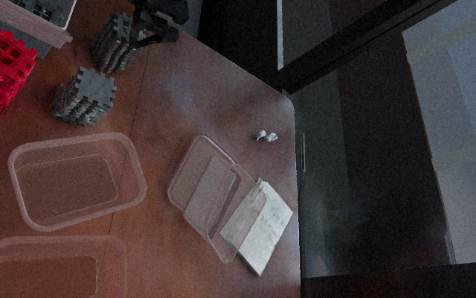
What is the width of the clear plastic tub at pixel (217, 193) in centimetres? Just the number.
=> 12.5
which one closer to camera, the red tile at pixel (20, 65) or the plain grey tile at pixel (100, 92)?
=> red tile
